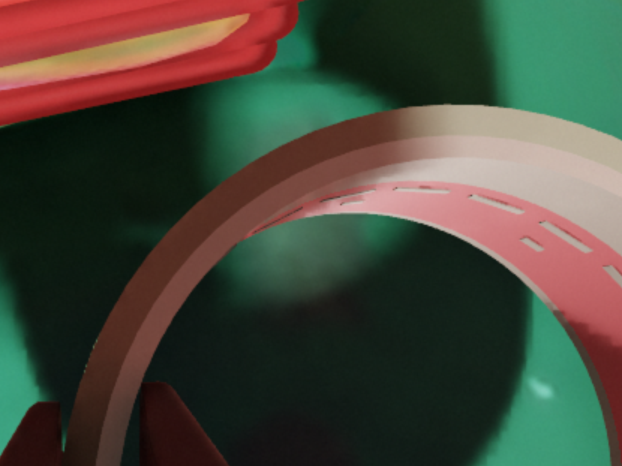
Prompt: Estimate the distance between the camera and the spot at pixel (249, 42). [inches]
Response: About 6.1 inches.

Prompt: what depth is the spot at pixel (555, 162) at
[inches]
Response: Maybe 4.6 inches.

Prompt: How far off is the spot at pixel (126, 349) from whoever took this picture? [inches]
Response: 4.1 inches from the camera.

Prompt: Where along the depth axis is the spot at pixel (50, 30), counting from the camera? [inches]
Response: About 5.5 inches from the camera.

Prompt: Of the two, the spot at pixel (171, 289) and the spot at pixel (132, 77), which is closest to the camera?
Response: The spot at pixel (171, 289), it seems.

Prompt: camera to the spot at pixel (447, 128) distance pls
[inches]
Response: Roughly 4.5 inches from the viewpoint.

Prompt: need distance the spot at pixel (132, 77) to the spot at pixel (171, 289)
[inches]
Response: Around 2.6 inches.

